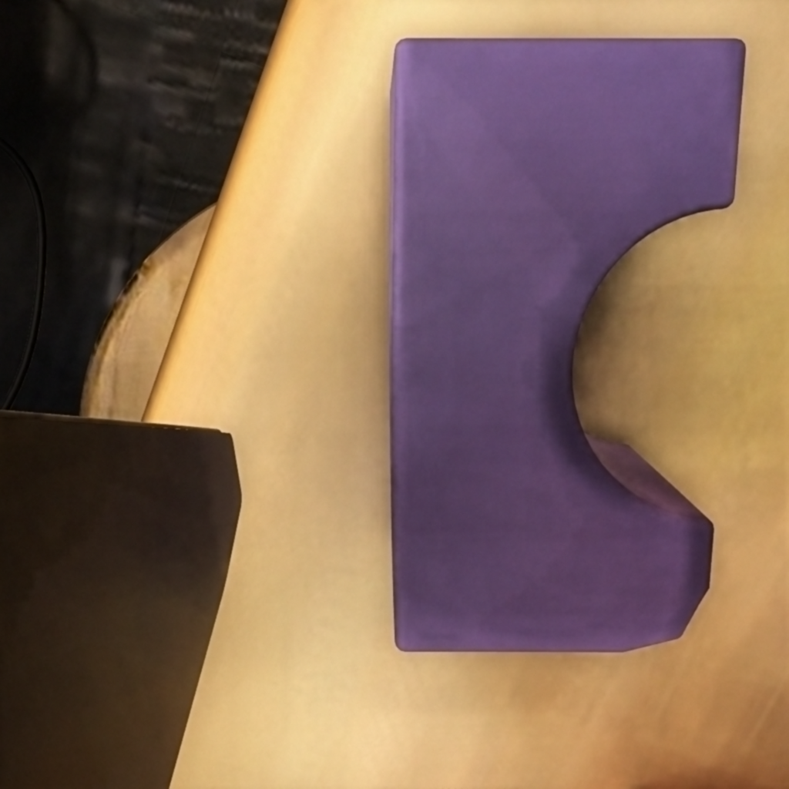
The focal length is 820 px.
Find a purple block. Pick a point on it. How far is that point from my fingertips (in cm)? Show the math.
Where the fingertips would meet: pixel (525, 463), depth ≈ 10.2 cm
Purple block: pixel (506, 261), depth ≈ 9.6 cm
Forward = object depth − fingertip depth = 9.6 − 10.2 = -0.6 cm
Right of the fingertips ≈ -0.3 cm
Down from the fingertips ≈ -2.4 cm
Straight-line distance = √(forward² + right² + down²) = √((-0.6)² + (-0.3)² + (-2.4)²) = 2.5 cm
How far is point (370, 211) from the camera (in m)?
0.131
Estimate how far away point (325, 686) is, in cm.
14.9
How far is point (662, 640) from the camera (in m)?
0.107
